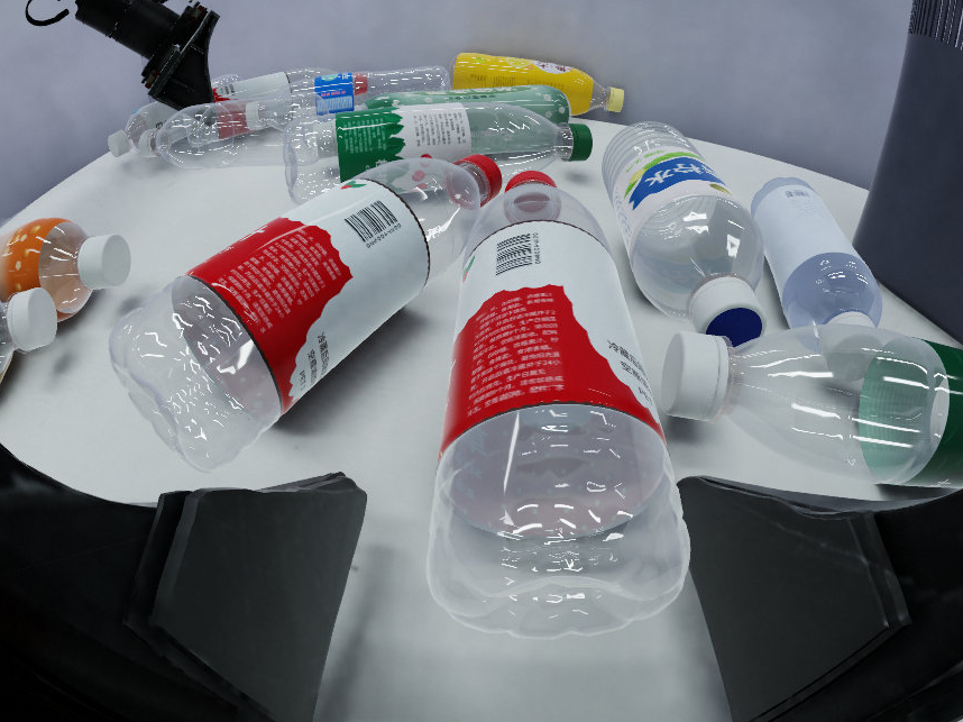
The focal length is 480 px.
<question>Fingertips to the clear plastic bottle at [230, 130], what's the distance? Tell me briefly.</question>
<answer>Looks like 39.1 cm.</answer>
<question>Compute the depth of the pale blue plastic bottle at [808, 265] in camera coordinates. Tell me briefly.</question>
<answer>Maybe 21.0 cm.</answer>
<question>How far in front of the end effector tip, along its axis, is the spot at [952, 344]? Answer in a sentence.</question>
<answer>That'd be 13.9 cm.</answer>
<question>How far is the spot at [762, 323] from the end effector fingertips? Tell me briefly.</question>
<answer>Roughly 12.1 cm.</answer>
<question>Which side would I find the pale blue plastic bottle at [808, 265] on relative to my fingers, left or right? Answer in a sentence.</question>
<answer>I'd say right.</answer>
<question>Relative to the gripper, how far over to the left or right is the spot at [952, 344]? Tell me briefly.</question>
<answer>Close to 33.6 cm right.</answer>
